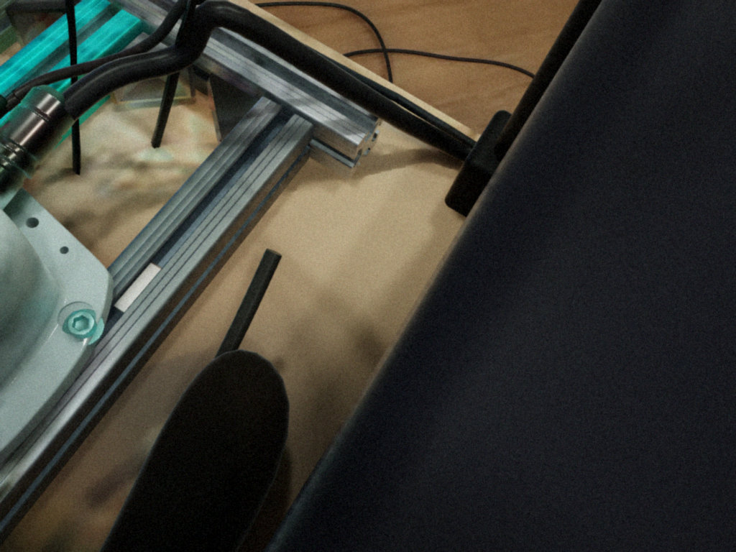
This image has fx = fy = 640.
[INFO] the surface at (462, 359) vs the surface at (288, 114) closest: The surface at (462, 359).
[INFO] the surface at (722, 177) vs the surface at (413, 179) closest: The surface at (722, 177).
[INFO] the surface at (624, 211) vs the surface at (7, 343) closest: The surface at (624, 211).
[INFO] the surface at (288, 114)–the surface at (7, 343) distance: 8.4 inches.
